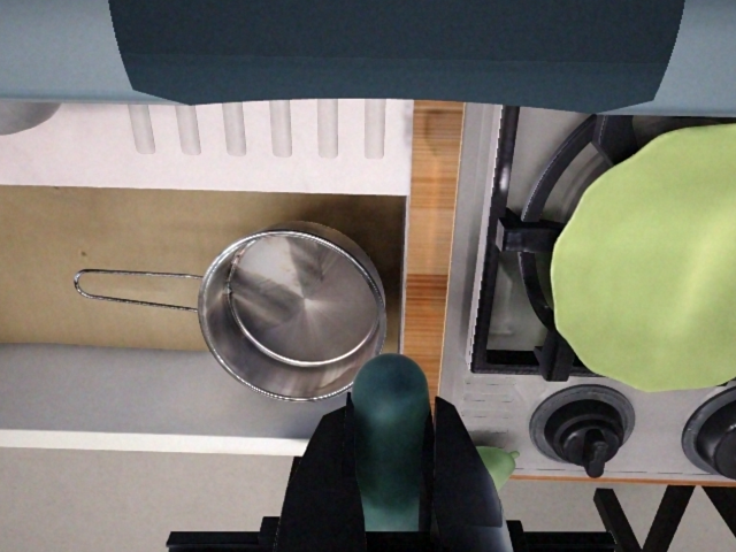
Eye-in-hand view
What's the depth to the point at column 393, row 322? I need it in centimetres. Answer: Around 33 cm
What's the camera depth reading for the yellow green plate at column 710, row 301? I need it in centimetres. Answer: Around 18 cm
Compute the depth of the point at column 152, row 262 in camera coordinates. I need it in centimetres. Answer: Around 33 cm
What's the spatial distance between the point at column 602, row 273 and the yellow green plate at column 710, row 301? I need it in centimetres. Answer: Around 4 cm
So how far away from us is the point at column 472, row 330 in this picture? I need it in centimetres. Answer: Around 21 cm
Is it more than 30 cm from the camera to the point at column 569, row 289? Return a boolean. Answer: False
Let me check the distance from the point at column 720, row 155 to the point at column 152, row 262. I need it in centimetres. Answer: Around 31 cm
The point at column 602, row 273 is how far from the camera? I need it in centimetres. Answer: Around 18 cm
